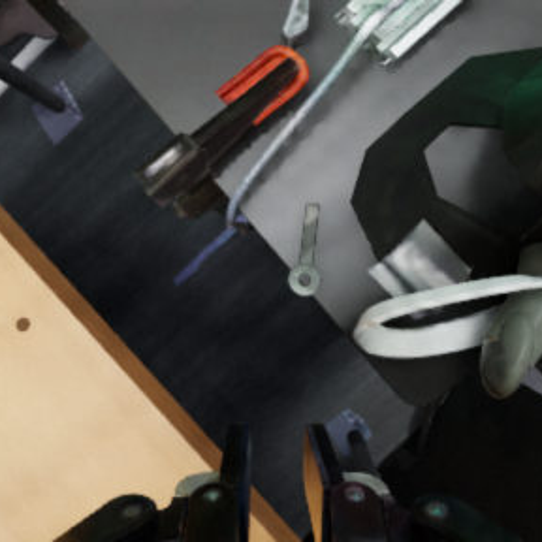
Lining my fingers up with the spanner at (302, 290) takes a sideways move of 1.8 cm right.
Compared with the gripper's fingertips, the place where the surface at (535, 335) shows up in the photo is higher.
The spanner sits 27.1 cm from the camera.
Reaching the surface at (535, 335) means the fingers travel 12.7 cm right, 2.1 cm up and 6.9 cm forward.
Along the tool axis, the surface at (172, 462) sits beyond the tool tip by 9.7 cm.
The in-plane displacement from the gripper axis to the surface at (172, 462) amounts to 5.6 cm left and 6.1 cm down.
